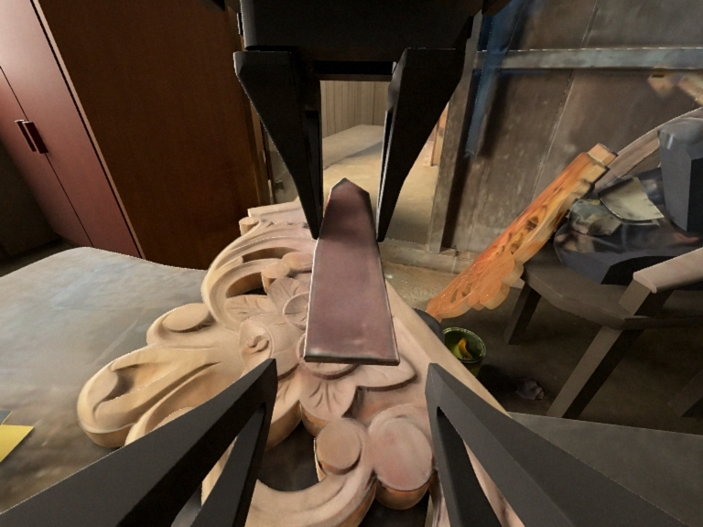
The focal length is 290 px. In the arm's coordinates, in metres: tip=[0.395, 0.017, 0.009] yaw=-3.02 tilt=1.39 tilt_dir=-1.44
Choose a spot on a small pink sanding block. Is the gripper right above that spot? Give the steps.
Small pink sanding block: at (343, 252)
Going straight down, the gripper lands at: (349, 472)
Gap right in the image ≈ -0.006 m
Gap up in the image ≈ 0.050 m
Image right, in the arm's axes = (cos(yaw), sin(yaw)) = (cos(-3.02), sin(-3.02)) = (-0.993, -0.121)
Image up, in the arm's axes = (-sin(yaw), cos(yaw)) = (0.121, -0.993)
Move = gap right × image right + gap up × image up = -0.006 × (-0.993, -0.121) + 0.050 × (0.121, -0.993) = (0.012, -0.049) m
Target = tip + move = (0.395, 0.017) + (0.012, -0.049) = (0.407, -0.032) m
Length of the move = √(0.012² + (-0.049)²) = 0.050 m
Lined up (within 0.02 m)? 0.050 ≥ 0.02, so no
